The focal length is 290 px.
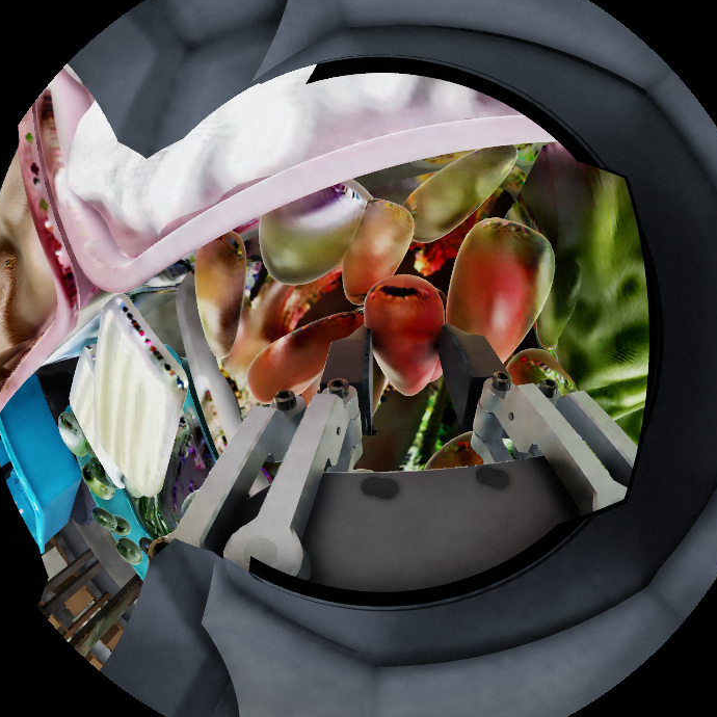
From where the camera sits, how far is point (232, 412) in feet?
0.733

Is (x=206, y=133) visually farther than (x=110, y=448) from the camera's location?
No

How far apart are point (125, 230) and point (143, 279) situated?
0.032 metres

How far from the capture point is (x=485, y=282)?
118mm

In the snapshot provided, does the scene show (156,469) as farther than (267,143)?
Yes

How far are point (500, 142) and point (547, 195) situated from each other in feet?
0.193

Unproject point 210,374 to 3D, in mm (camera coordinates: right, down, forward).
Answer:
(-119, 13, 209)

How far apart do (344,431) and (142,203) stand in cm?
11.0

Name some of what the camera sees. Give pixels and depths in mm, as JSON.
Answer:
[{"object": "red pepper", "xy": [396, 303], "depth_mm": 102}]

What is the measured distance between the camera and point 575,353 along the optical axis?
13.5 centimetres

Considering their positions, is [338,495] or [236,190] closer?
[338,495]

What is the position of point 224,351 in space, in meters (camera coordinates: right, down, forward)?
(-0.088, -0.004, 0.176)

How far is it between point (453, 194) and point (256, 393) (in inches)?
6.37

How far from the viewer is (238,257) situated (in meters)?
0.141

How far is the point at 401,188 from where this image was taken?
16.6 centimetres

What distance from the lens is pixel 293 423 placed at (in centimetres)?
6.5

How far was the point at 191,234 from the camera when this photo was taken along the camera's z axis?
0.078 meters

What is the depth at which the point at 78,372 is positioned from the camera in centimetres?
18.3
